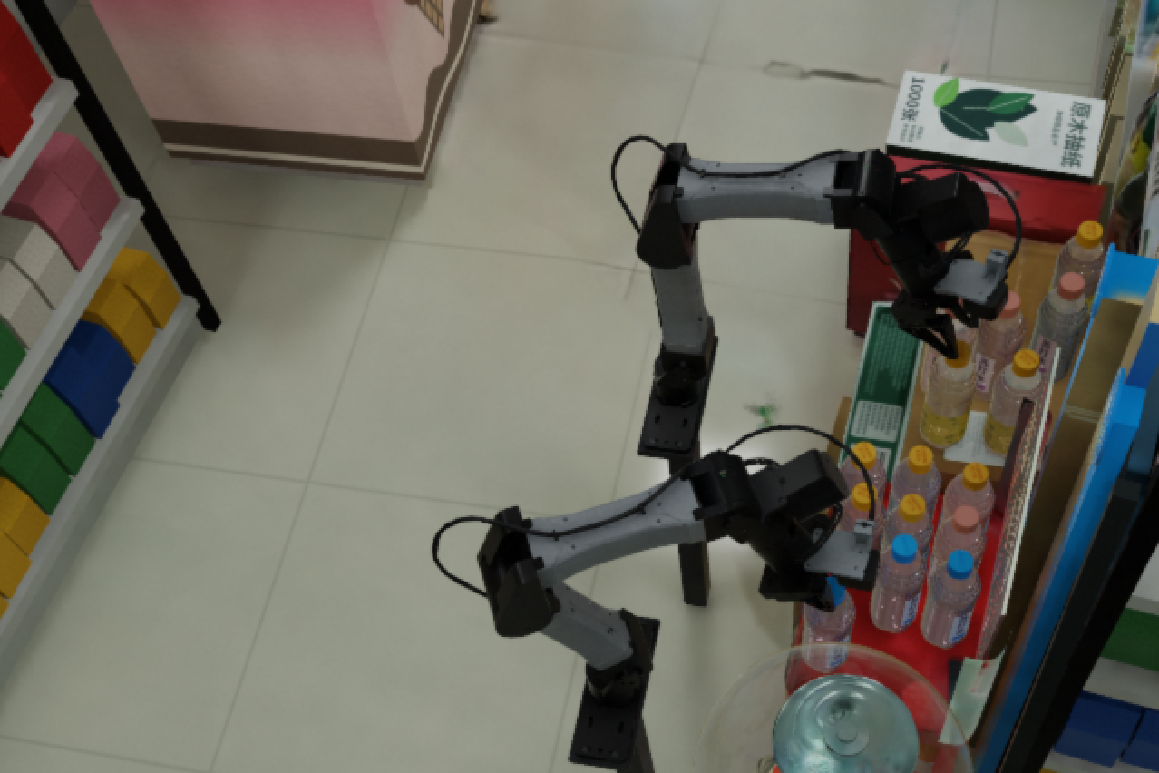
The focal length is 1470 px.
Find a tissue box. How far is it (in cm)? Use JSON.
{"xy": [993, 136], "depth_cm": 216.6}
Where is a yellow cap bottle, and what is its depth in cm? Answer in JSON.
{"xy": [938, 403], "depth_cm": 187.6}
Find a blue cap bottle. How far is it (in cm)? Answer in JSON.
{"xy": [951, 614], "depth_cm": 180.1}
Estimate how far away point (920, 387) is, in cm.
202.2
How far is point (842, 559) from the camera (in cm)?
160.2
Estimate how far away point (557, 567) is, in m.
1.510
